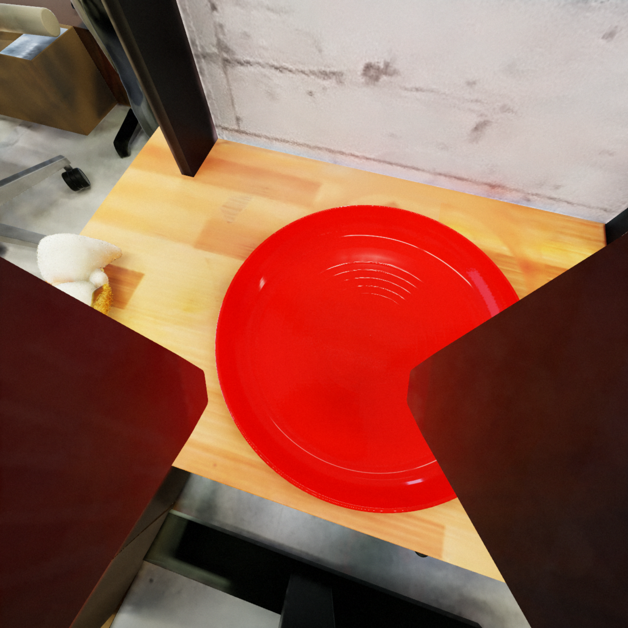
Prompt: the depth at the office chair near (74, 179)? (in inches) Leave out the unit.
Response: 38.2

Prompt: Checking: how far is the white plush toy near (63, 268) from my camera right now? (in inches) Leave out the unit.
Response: 6.8

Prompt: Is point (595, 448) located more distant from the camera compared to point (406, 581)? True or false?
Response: False

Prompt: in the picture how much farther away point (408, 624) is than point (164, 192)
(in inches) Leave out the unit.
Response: 11.8

